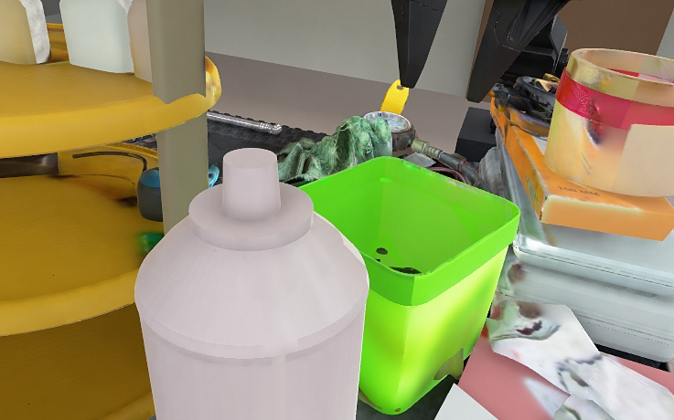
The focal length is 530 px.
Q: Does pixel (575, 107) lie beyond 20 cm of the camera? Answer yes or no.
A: Yes.
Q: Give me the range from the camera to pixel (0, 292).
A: 23.7 cm.
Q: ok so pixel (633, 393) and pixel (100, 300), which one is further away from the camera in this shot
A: Pixel (633, 393).
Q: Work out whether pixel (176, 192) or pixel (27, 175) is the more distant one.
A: Pixel (27, 175).
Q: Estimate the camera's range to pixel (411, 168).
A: 39.2 cm.
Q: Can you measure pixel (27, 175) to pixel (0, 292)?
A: 13.9 cm.
